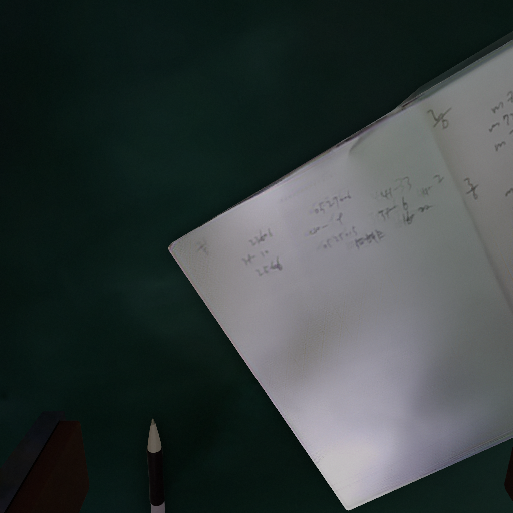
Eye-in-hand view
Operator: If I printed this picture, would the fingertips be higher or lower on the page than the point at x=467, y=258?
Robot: Lower
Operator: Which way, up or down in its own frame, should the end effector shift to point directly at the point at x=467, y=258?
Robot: Down
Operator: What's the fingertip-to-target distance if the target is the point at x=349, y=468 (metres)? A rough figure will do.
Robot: Around 0.22 metres
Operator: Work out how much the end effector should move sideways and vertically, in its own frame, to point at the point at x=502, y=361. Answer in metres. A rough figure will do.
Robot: 0.13 metres right, 0.08 metres down
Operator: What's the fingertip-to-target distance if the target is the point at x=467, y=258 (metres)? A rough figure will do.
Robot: Around 0.19 metres
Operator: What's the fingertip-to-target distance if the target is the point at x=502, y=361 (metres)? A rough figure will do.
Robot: Around 0.22 metres
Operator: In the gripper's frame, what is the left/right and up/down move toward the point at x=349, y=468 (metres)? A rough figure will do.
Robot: 0.05 metres right, 0.15 metres down
